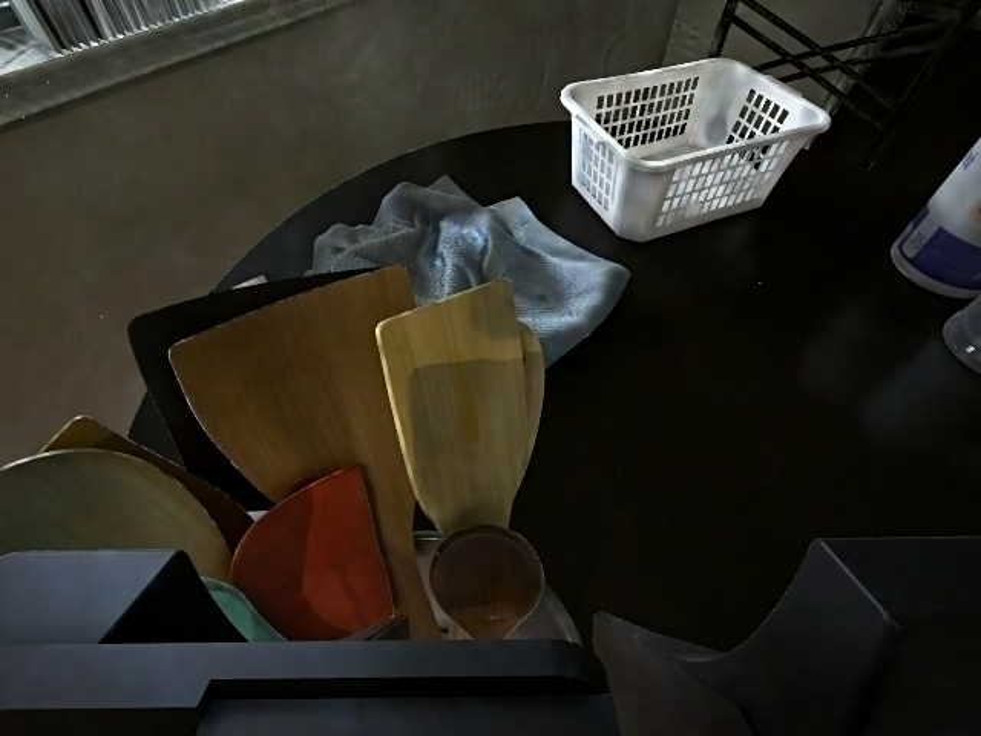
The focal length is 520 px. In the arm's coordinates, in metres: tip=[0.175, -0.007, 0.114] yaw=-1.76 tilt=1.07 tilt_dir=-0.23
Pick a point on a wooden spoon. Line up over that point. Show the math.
Wooden spoon: at (508, 574)
Going straight down, the gripper lands at: (489, 673)
Offset right in the image ≈ 0.007 m
Offset up in the image ≈ 0.030 m
Image right, in the arm's axes = (cos(yaw), sin(yaw)) = (cos(-1.76), sin(-1.76)) = (-0.188, -0.982)
Image up, in the arm's axes = (-sin(yaw), cos(yaw)) = (0.982, -0.188)
Move = offset right × image right + offset up × image up = 0.007 × (-0.188, -0.982) + 0.030 × (0.982, -0.188) = (0.028, -0.013) m
New position = tip + move = (0.175, -0.007) + (0.028, -0.013) = (0.203, -0.020) m
Distance to move = √(0.028² + (-0.013)²) = 0.031 m
Lined up to begin with (within 0.02 m)? 0.031 ≥ 0.02, so no
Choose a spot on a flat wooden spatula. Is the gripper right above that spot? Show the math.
Flat wooden spatula: at (454, 474)
Going straight down, the gripper lands at: (489, 673)
Offset right in the image ≈ -0.015 m
Offset up in the image ≈ 0.053 m
Image right, in the arm's axes = (cos(yaw), sin(yaw)) = (cos(-1.76), sin(-1.76)) = (-0.188, -0.982)
Image up, in the arm's axes = (-sin(yaw), cos(yaw)) = (0.982, -0.188)
Move = offset right × image right + offset up × image up = -0.015 × (-0.188, -0.982) + 0.053 × (0.982, -0.188) = (0.055, 0.005) m
New position = tip + move = (0.175, -0.007) + (0.055, 0.005) = (0.230, -0.002) m
Distance to move = √(0.055² + 0.005²) = 0.055 m
Lined up (within 0.02 m)? 0.055 ≥ 0.02, so no
